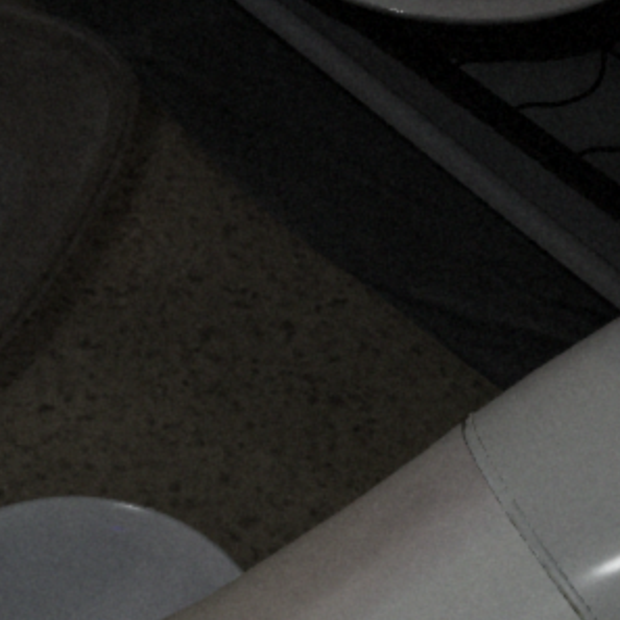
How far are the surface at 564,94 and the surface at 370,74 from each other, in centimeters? 10 cm
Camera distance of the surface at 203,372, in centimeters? 136 cm
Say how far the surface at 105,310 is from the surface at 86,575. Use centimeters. 18 cm
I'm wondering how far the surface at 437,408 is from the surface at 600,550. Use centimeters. 72 cm
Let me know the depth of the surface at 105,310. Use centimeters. 138 cm
